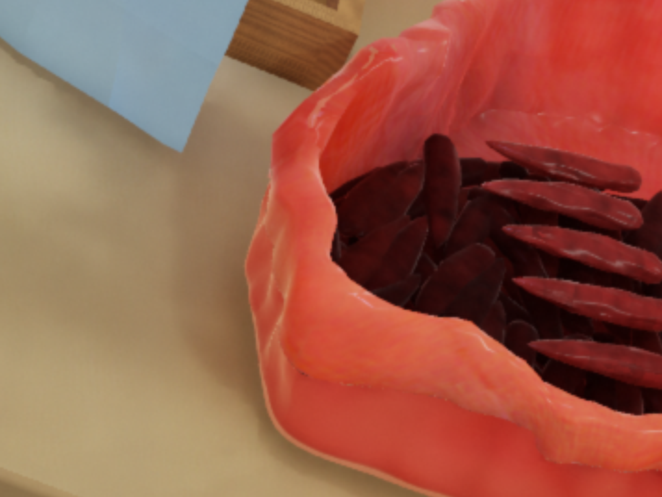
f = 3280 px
Question: Where along the depth axis is the dried red chili seen at (598, 206), counting from the camera (centimeters)? No need to be exact. Just the number.
Answer: 95

Question: Give me the depth of the spot at (544, 197). (Unit: centimeters) No need to be exact. Just the number.
Answer: 95

Question: When you look at this picture and think about how far things are from the camera, which would you say is nearer, the spot at (518, 110) or the spot at (546, 408)?
Answer: spot at (546, 408)

